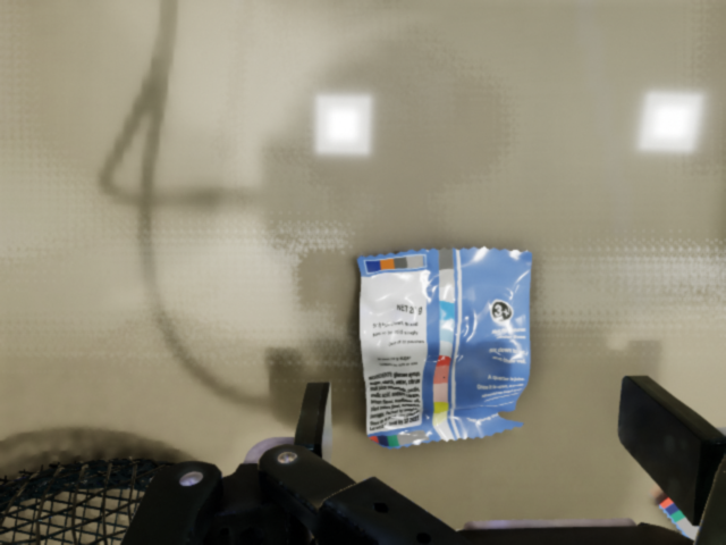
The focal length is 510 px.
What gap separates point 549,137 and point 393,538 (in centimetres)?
16.0

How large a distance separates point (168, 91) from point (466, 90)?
0.110 metres

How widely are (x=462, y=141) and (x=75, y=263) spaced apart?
0.159m

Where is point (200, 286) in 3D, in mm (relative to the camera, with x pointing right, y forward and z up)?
(-65, 203, -6)

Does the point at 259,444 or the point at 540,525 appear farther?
the point at 259,444

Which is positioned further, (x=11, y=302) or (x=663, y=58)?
(x=11, y=302)

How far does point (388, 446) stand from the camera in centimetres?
20.9

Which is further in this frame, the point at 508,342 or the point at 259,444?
the point at 508,342

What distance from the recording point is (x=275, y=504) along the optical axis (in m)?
0.102

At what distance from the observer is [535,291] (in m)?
0.203

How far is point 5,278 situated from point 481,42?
205mm

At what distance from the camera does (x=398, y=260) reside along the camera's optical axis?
7.62 inches

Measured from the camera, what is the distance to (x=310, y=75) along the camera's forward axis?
0.186 m

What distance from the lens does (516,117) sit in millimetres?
189

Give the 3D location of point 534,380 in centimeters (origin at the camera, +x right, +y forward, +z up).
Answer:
(7.2, 21.1, -4.5)

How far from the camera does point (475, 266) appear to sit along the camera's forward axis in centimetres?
19.6

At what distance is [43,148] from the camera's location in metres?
0.191

